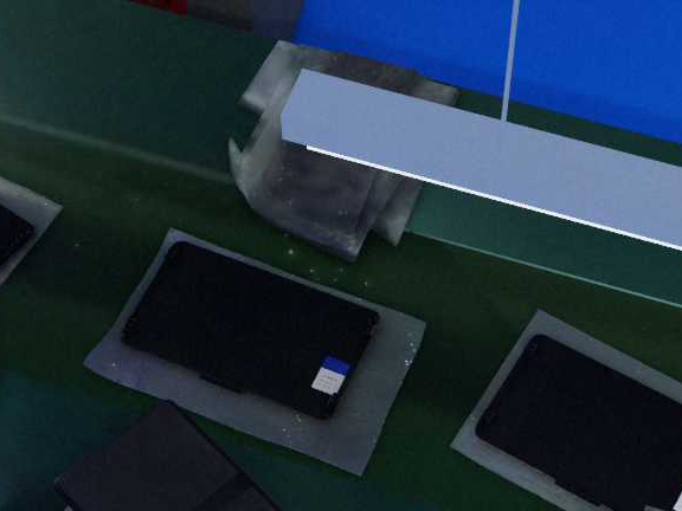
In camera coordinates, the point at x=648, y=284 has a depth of 2.49 meters.
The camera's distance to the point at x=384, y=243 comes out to 2.54 meters.
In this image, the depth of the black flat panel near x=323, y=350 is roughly 2.43 meters.
